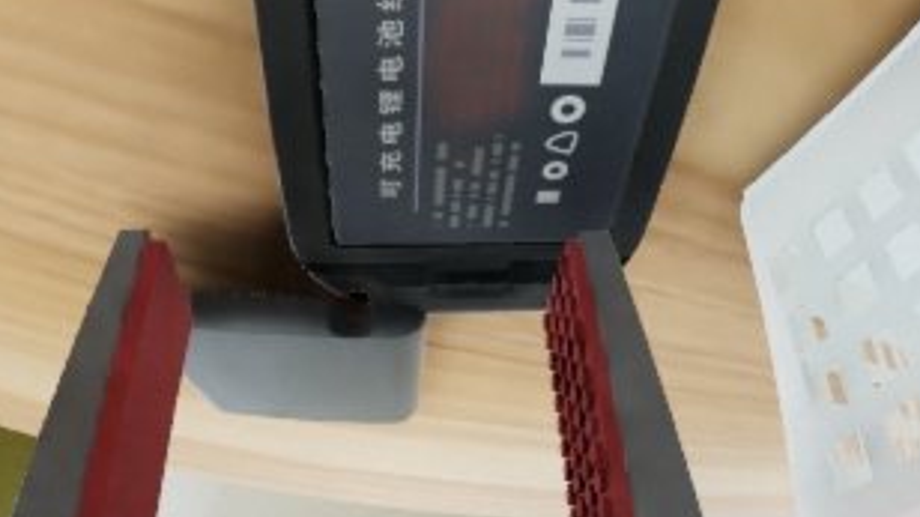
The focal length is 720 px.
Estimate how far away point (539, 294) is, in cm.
13.9
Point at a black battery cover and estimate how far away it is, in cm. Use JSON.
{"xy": [261, 342], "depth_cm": 14.2}
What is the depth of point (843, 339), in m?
0.109
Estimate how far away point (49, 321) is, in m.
0.188
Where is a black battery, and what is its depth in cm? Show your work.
Location: (446, 22)
Endpoints: (320, 44), (666, 44)
Apparent size = 666 - 320 = 346 px
Real size ≈ 5.2 cm
Distance from the camera = focal length · real size / apparent size = 720 · 5.2 / 346 = 10.8 cm
